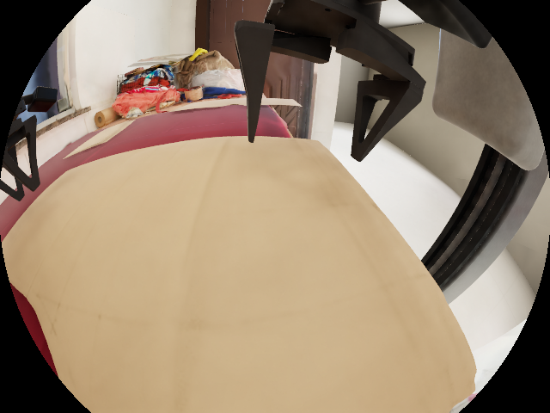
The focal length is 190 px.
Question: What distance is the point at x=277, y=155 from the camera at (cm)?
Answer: roughly 17.1 cm

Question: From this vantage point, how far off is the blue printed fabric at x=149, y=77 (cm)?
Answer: roughly 56.3 cm

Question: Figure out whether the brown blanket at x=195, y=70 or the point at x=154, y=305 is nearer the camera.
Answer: the point at x=154, y=305

